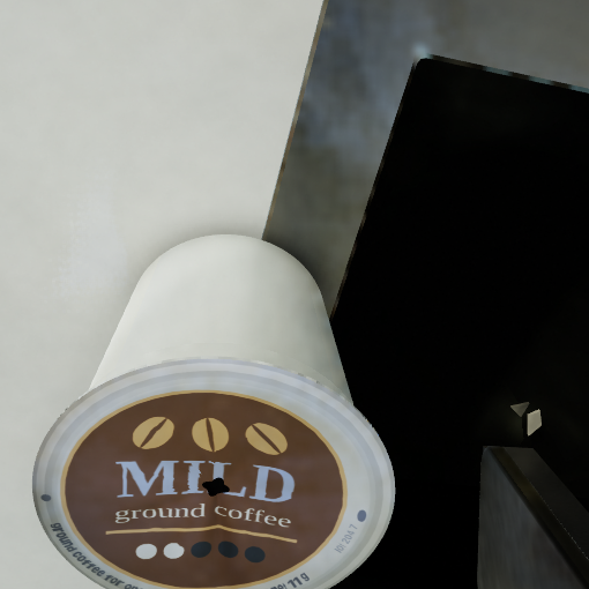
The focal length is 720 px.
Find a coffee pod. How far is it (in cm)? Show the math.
Position in the image: (204, 416)
Endpoints: (100, 362), (384, 533)
Apparent size = √((384 - 100)² + (533 - 362)²) = 332 px
Real size ≈ 4.7 cm
Depth = focal length · real size / apparent size = 720 · 4.7 / 332 = 10.2 cm
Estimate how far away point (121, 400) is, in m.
0.09
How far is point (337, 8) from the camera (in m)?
0.11
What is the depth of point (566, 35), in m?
0.12
